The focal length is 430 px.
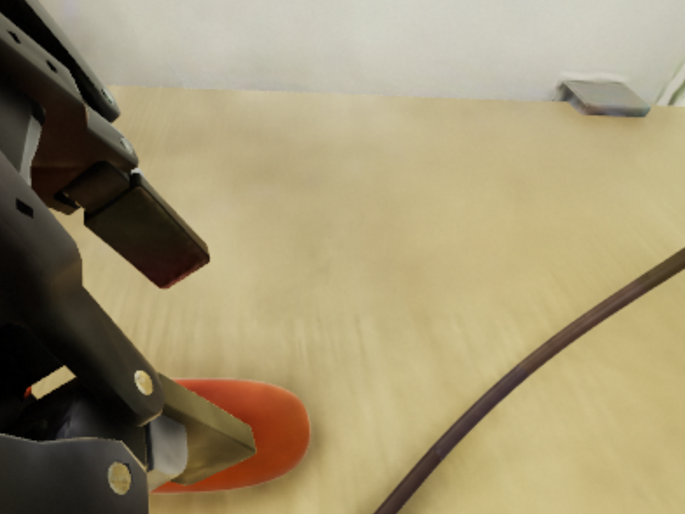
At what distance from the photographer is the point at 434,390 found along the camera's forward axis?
0.185 m

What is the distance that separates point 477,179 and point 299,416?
0.239 m

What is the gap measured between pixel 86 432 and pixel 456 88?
18.38 inches

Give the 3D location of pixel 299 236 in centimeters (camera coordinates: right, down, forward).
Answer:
(-2.9, -0.8, 25.2)

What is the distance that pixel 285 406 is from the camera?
14.2 centimetres

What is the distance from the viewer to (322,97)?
1.342 ft

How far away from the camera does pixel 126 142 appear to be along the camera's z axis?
0.385ft

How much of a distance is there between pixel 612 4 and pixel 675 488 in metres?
0.407

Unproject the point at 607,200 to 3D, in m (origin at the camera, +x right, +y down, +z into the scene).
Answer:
(0.165, -0.030, 0.333)

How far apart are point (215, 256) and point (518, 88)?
36.7cm

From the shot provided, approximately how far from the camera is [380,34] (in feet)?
1.385

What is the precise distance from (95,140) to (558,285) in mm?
232

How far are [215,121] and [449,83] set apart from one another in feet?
0.755

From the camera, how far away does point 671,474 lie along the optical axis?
176mm

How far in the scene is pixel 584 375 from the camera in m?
0.207

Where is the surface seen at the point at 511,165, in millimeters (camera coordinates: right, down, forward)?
(112, -59, 354)

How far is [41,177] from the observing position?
0.329 feet

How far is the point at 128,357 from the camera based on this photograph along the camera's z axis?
0.063 meters
